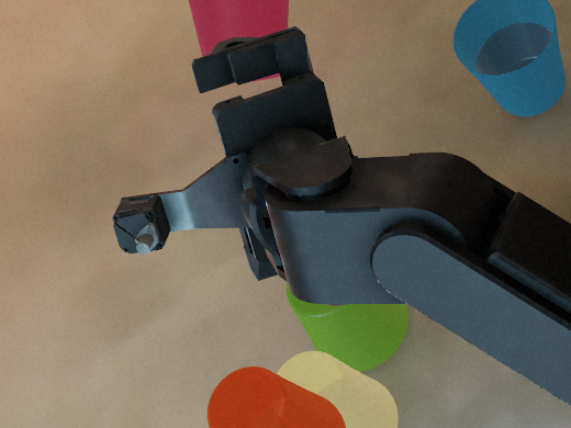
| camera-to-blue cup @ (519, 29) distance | 112 centimetres. |
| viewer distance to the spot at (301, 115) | 82 centimetres. |
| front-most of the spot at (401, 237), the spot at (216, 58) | The spot at (401, 237). |
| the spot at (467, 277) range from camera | 70 centimetres. |
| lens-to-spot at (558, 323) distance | 69 centimetres. |
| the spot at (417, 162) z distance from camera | 74 centimetres. |
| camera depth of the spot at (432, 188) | 72 centimetres. |
